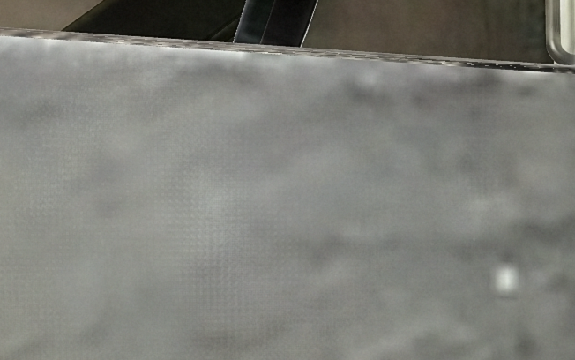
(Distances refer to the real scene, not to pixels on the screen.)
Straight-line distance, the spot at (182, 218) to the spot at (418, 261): 1.1 inches.
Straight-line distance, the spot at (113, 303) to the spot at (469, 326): 1.7 inches.
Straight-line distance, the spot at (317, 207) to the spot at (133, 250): 0.9 inches.
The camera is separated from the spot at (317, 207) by 8.0 inches.
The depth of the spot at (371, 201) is 8.0 inches.
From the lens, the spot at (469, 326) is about 7.7 inches away.
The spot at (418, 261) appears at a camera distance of 7.9 inches.
